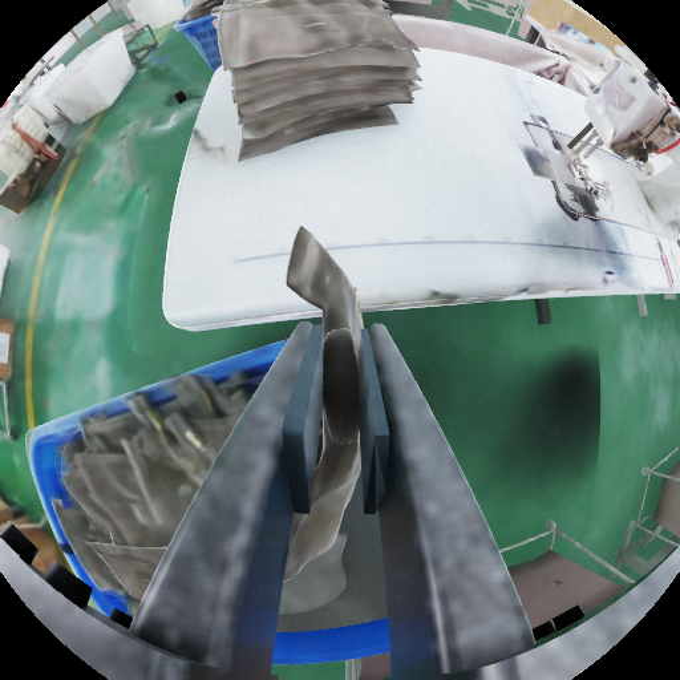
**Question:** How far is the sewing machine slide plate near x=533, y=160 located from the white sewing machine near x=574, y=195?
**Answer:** Around 8.3 cm, point to point.

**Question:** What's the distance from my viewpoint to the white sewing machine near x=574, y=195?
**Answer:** I'd estimate 28.0 cm.

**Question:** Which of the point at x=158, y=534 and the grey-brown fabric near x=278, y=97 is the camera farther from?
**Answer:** Farther: the point at x=158, y=534

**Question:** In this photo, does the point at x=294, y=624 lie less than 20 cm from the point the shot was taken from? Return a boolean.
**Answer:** false

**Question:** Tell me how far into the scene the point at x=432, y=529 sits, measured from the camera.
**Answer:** About 2.1 cm from the camera.

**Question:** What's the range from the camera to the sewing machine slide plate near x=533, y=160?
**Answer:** Around 28.6 cm.

